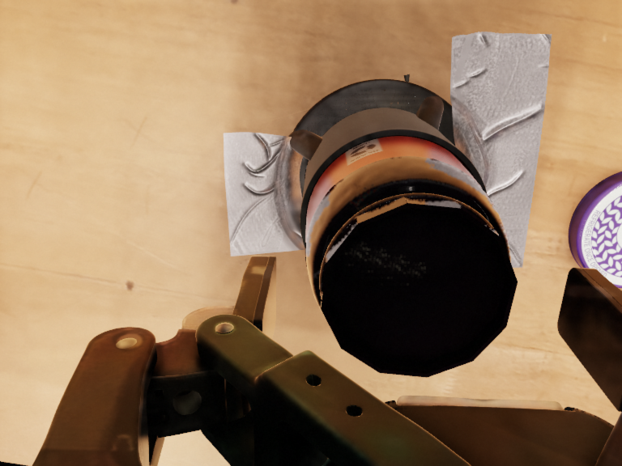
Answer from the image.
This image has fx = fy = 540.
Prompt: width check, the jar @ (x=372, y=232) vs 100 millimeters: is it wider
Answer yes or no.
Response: no

